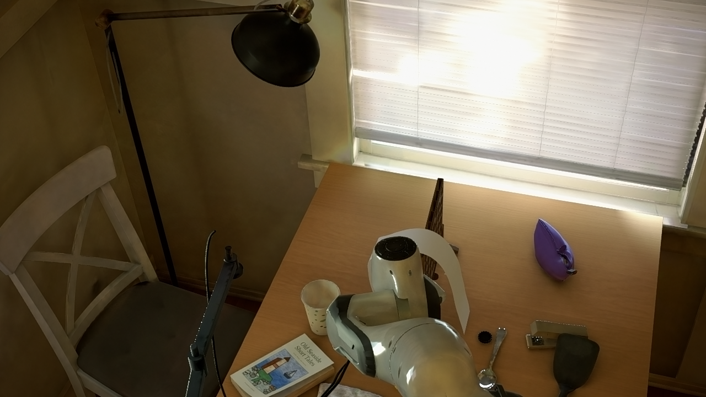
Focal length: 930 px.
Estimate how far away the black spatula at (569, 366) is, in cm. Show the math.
Physical size ≈ 8.4 cm
Edge pixels: (553, 362), (591, 372)
Size in the image = √((591 - 553)² + (372 - 362)²) = 39 px
Depth = focal length · physical size / size in the image = 930 · 8.4 / 39 = 200.3 cm
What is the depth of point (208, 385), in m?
2.374
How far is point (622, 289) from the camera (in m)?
2.206
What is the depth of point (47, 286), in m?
2.644
